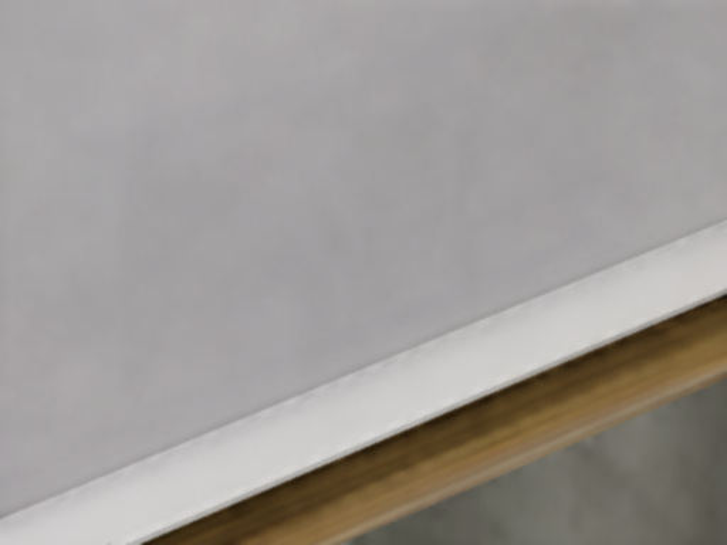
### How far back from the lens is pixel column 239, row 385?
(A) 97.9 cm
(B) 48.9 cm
(B)

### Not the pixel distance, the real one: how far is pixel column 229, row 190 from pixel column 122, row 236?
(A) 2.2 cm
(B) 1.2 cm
(A)

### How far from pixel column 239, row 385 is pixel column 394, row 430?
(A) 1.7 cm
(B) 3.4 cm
(B)

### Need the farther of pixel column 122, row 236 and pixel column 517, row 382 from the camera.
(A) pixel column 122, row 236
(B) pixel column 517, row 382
(B)

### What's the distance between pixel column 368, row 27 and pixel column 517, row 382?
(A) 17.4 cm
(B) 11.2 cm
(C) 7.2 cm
(B)

